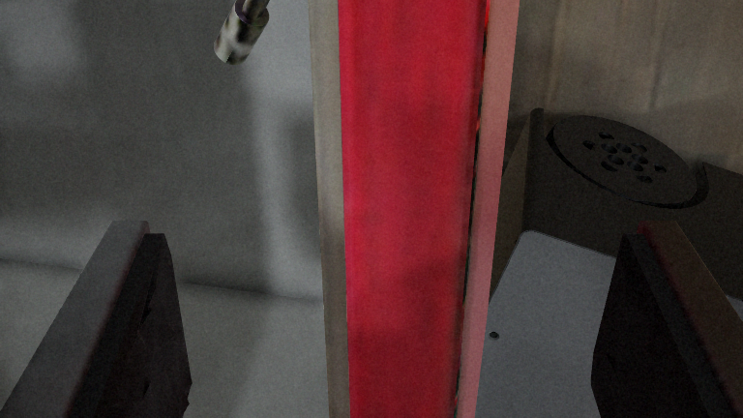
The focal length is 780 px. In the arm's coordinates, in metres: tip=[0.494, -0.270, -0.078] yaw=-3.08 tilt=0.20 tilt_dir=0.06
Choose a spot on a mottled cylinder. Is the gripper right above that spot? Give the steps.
Mottled cylinder: at (251, 22)
Spot straight below the gripper: (407, 257)
Gap right in the image ≈ -0.036 m
Gap up in the image ≈ 0.011 m
Image right, in the arm's axes = (cos(yaw), sin(yaw)) = (cos(-3.08), sin(-3.08)) = (-0.998, -0.062)
Image up, in the arm's axes = (-sin(yaw), cos(yaw)) = (0.062, -0.998)
Move = gap right * image right + gap up * image up = -0.036 * (-0.998, -0.062) + 0.011 * (0.062, -0.998) = (0.037, -0.009) m
New position = tip + move = (0.494, -0.270) + (0.037, -0.009) = (0.531, -0.279) m
Distance to move = sqrt(0.037^2 + (-0.009)^2) = 0.038 m
Lined up (within 0.02 m)? 0.038 >= 0.02, so no
